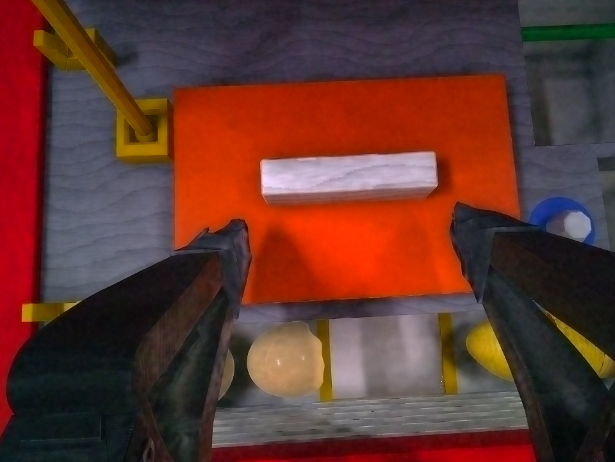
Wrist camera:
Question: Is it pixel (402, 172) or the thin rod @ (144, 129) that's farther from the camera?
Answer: thin rod @ (144, 129)

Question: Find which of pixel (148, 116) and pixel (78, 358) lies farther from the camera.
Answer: pixel (148, 116)

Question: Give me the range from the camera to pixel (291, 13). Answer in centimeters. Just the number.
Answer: 19.7

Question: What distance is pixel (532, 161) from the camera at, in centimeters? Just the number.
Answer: 18.5

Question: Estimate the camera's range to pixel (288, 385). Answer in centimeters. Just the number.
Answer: 23.3

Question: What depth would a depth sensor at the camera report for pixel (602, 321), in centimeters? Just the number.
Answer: 8.0

